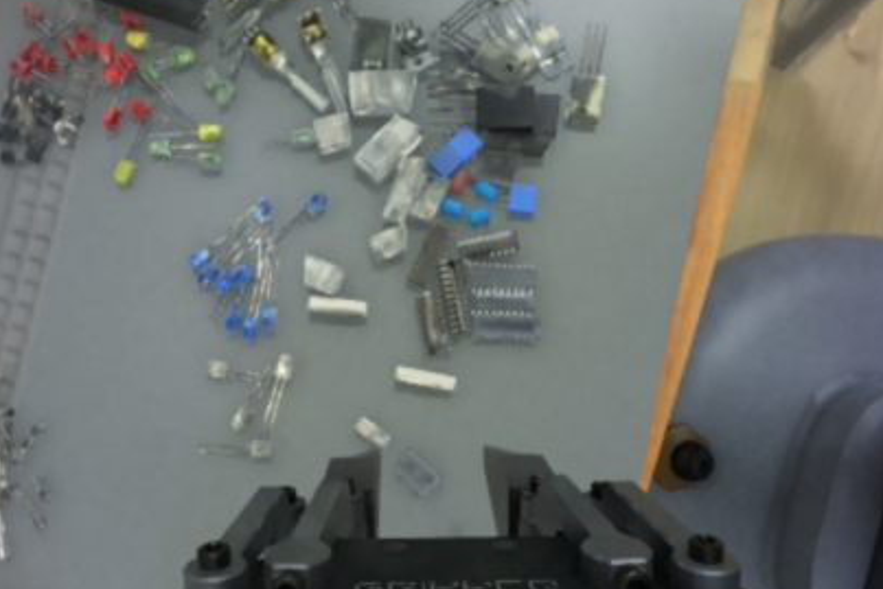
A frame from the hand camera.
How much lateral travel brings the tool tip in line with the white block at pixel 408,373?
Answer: left 0.3 in
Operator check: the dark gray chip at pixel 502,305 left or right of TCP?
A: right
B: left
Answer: A
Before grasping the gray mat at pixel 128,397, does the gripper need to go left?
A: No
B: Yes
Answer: B
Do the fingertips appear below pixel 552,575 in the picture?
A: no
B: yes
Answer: A
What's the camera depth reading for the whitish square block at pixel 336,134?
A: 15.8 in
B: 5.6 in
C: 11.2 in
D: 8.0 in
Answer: C
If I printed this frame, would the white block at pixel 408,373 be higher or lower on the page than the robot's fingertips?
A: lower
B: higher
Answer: B
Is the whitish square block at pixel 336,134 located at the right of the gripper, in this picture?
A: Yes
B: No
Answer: B
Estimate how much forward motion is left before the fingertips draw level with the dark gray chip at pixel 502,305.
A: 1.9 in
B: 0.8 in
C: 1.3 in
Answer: A
